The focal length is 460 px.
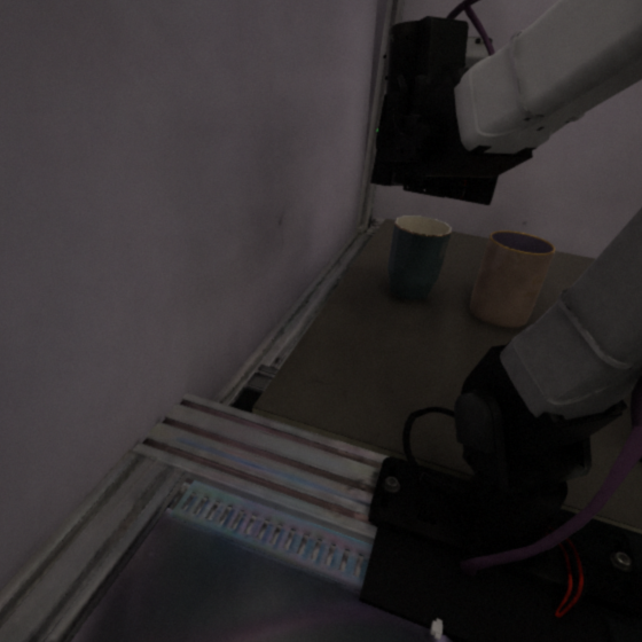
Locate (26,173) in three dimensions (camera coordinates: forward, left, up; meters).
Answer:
(0.259, 0.166, 0.083)

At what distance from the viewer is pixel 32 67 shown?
0.25 metres

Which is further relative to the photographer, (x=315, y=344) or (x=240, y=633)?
(x=315, y=344)

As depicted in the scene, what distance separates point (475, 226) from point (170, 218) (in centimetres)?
80.9

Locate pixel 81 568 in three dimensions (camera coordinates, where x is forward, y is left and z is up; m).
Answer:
(0.318, 0.166, -0.172)

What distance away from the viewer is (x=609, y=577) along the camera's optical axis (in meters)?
0.34

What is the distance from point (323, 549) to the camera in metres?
0.35

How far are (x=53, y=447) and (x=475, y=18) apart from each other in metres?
0.48

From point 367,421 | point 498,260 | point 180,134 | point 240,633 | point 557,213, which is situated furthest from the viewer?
point 557,213

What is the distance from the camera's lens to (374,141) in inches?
39.44

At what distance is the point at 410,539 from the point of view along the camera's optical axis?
361mm

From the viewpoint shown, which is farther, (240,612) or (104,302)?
(104,302)

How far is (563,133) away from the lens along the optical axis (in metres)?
0.91

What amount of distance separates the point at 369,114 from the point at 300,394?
28.99 inches

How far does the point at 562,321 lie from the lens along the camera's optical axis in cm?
26.9

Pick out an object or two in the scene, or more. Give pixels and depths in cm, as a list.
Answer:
- blue green cup [422,256]: 66.1 cm

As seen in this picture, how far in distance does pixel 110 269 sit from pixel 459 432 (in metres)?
0.28

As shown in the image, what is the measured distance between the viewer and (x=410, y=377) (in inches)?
21.46
